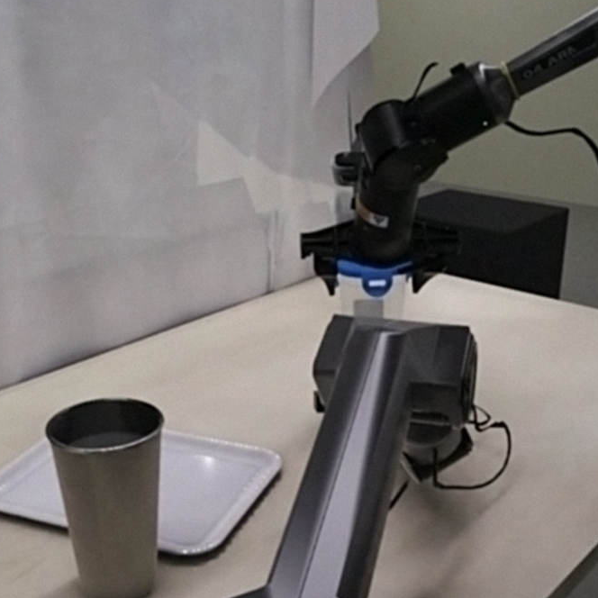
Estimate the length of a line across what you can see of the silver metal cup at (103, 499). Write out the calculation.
True size ≈ 7.5 cm
Endpoints: (61, 497), (159, 502)
Size in the image = √((159 − 61)² + (502 − 497)²) = 98 px
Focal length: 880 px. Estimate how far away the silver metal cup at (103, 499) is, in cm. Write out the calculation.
Distance from the camera = focal length × true size / size in the image = 880 × 7.5 / 98 = 67.3 cm
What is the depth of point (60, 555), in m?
0.76
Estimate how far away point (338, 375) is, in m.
0.48
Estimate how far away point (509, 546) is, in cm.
76.9
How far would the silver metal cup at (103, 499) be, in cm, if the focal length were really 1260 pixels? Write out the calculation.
Distance from the camera = focal length × true size / size in the image = 1260 × 7.5 / 98 = 96.4 cm
